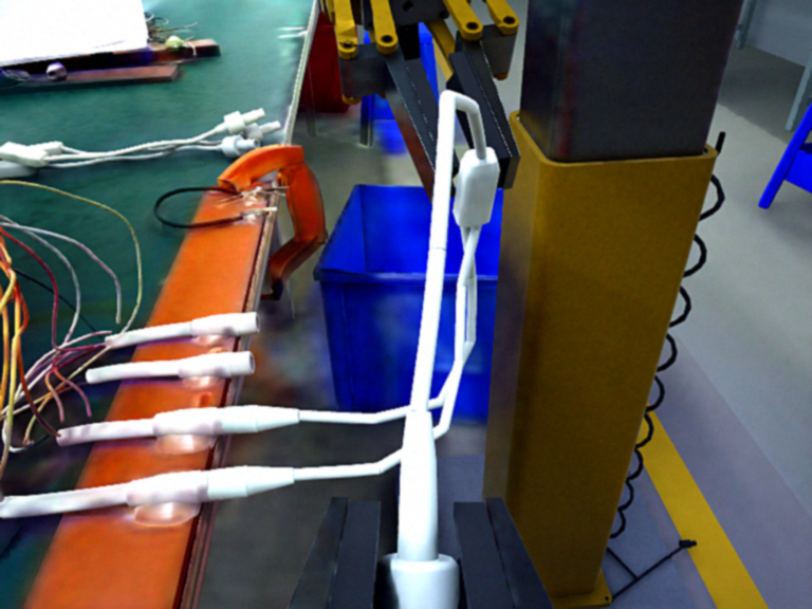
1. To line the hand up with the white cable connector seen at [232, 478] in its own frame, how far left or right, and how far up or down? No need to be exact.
left 7 centimetres / down 3 centimetres
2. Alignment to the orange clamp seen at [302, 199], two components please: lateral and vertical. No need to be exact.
left 10 centimetres / up 9 centimetres
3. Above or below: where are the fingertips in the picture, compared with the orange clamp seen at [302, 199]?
below
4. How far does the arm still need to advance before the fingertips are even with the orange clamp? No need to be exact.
about 42 centimetres
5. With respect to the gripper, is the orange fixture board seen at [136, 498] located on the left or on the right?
left
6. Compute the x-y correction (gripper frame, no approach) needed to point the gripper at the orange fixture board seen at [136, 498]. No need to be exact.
left 11 centimetres / down 3 centimetres
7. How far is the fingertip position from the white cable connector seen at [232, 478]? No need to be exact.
about 12 centimetres
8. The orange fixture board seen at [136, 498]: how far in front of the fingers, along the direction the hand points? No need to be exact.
about 9 centimetres
